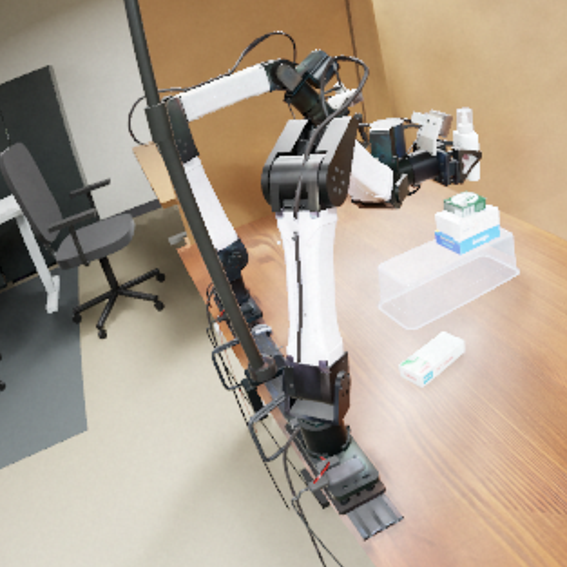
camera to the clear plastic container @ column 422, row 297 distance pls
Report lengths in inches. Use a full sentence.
The range from the camera to the clear plastic container @ column 422, row 297 is 37.5 inches.
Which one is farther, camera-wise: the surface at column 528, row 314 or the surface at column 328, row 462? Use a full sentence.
Checking the surface at column 528, row 314 against the surface at column 328, row 462, the farther from the camera turns out to be the surface at column 528, row 314.
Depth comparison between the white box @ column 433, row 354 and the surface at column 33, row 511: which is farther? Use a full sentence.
Ranking the white box @ column 433, row 354 and the surface at column 33, row 511 by depth, the farther comes out as the surface at column 33, row 511.
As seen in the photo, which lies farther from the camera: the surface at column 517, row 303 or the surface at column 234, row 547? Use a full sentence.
Between the surface at column 517, row 303 and the surface at column 234, row 547, the greater distance from the camera belongs to the surface at column 234, row 547.
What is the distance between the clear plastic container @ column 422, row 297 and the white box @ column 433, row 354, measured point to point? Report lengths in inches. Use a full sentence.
Between the clear plastic container @ column 422, row 297 and the white box @ column 433, row 354, the distance is 5.5 inches.
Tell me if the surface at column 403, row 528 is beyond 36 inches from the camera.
Nope
